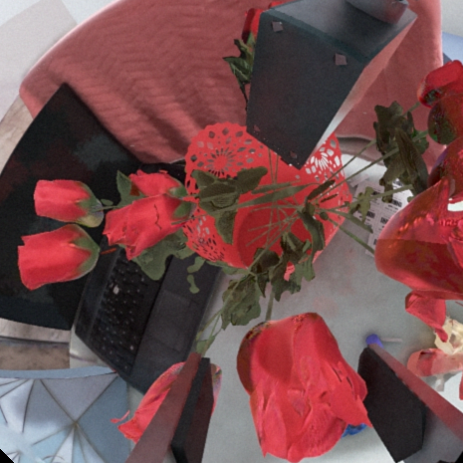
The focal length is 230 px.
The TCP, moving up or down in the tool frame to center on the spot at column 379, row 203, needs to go 9 centimetres up.
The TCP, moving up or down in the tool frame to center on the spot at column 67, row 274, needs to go 3 centimetres up.
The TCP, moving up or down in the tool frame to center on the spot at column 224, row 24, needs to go 28 centimetres up.
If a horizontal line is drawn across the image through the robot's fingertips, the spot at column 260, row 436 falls below it.
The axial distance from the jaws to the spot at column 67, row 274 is 3 centimetres.
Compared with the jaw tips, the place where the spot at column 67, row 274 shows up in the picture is higher.
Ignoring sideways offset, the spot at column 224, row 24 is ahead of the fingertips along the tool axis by 12 centimetres.
